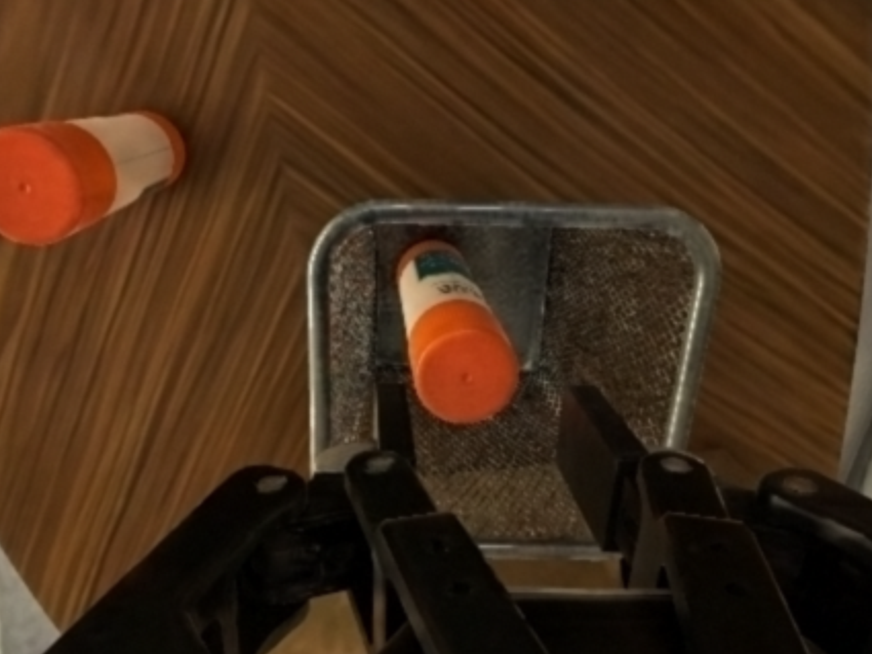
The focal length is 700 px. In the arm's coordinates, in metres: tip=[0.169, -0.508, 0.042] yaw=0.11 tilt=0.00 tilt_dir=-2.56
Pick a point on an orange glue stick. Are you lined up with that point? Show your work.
Orange glue stick: pixel (152, 162)
Going straight down, the gripper lands at: (472, 394)
Offset right in the image ≈ -0.095 m
Offset up in the image ≈ 0.051 m
Image right, in the arm's axes = (cos(yaw), sin(yaw)) = (cos(0.11), sin(0.11)) = (0.994, 0.110)
Image up, in the arm's axes = (-sin(yaw), cos(yaw)) = (-0.110, 0.994)
Move = offset right × image right + offset up × image up = -0.095 × (0.994, 0.110) + 0.051 × (-0.110, 0.994) = (-0.100, 0.040) m
Goal = tip + move = (0.169, -0.508) + (-0.100, 0.040) = (0.069, -0.468) m
Length of the move = √((-0.100)² + 0.040²) = 0.108 m
Lined up (within 0.02 m)? 0.108 ≥ 0.02, so no
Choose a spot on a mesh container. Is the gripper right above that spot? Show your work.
Mesh container: pixel (513, 267)
Going straight down, the gripper lands at: (472, 394)
Offset right in the image ≈ 0.031 m
Offset up in the image ≈ 0.008 m
Image right, in the arm's axes = (cos(yaw), sin(yaw)) = (cos(0.11), sin(0.11)) = (0.994, 0.110)
Image up, in the arm's axes = (-sin(yaw), cos(yaw)) = (-0.110, 0.994)
Move = offset right × image right + offset up × image up = 0.031 × (0.994, 0.110) + 0.008 × (-0.110, 0.994) = (0.030, 0.011) m
Goal = tip + move = (0.169, -0.508) + (0.030, 0.011) = (0.199, -0.497) m
Length of the move = √(0.030² + 0.011²) = 0.032 m
Lined up (within 0.02 m)? 0.032 ≥ 0.02, so no
